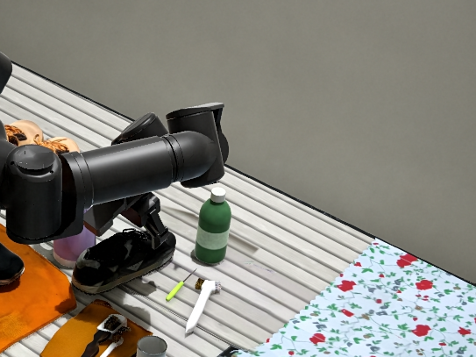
| the green bottle at pixel (217, 215) distance from lens | 3.01 meters |
| distance between the dark handled shoe brush at pixel (88, 353) and the black sneaker at pixel (120, 263) | 0.22 meters |
| the green bottle at pixel (217, 215)_width | 0.06 meters |
| the dark handled shoe brush at pixel (88, 353) z distance from camera | 2.82 meters |
